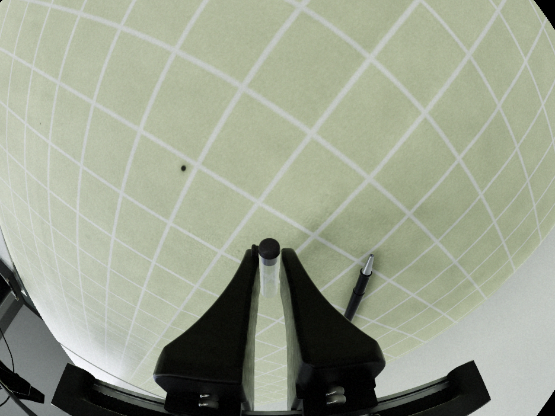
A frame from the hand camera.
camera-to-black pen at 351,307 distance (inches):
7
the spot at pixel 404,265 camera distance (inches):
6
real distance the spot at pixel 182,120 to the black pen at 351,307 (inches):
7
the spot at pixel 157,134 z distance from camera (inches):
4
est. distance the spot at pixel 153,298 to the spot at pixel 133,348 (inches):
8
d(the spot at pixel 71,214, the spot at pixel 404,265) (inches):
11
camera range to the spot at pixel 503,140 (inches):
4
